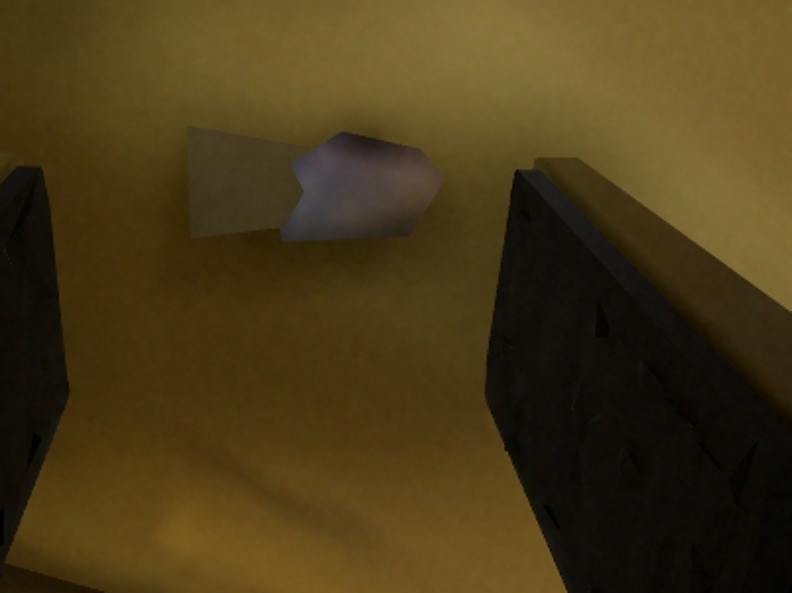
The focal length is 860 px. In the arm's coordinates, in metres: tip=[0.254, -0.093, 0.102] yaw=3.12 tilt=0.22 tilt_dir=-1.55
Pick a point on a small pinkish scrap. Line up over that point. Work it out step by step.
Small pinkish scrap: pixel (223, 176)
Spot straight below the gripper: (277, 219)
Offset right in the image: about -0.007 m
Offset up in the image: about 0.007 m
Image right, in the arm's axes = (cos(yaw), sin(yaw)) = (cos(3.12), sin(3.12)) = (-1.000, 0.022)
Image up, in the arm's axes = (-sin(yaw), cos(yaw)) = (-0.022, -1.000)
Move = offset right * image right + offset up * image up = -0.007 * (-1.000, 0.022) + 0.007 * (-0.022, -1.000) = (0.007, -0.007) m
Goal = tip + move = (0.254, -0.093) + (0.007, -0.007) = (0.261, -0.100) m
Distance to move = sqrt(0.007^2 + (-0.007)^2) = 0.010 m
Lined up already (within 0.02 m)? 0.010 < 0.02, so yes
